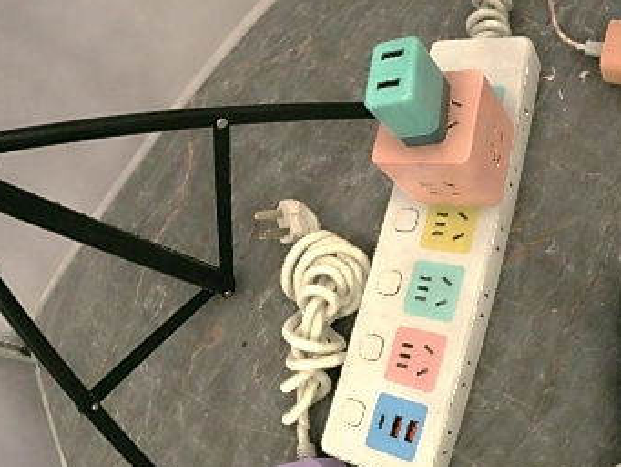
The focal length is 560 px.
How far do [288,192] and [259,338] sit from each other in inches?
4.86

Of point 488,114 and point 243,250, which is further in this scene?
point 243,250

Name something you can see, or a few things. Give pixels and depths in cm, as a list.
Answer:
- long white power strip (416, 380): 31.0 cm

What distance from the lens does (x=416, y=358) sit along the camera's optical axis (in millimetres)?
315

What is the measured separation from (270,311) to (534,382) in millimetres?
213

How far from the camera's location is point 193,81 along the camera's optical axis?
630mm

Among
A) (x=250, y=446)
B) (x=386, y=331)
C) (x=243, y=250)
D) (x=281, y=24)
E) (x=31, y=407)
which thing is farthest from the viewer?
(x=31, y=407)

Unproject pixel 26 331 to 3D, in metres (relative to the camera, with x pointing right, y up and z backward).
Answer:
(-0.166, -0.052, -0.291)

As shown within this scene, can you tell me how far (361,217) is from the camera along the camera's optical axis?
412 mm

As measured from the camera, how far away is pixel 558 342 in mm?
297

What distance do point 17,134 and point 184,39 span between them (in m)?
0.364

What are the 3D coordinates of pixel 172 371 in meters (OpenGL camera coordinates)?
(-0.126, -0.121, -0.479)

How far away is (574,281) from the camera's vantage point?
0.304m

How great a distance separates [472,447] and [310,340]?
124mm

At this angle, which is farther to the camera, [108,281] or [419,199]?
[108,281]

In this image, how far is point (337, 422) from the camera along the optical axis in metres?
0.330

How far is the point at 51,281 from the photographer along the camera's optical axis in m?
0.685

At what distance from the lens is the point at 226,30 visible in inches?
24.41
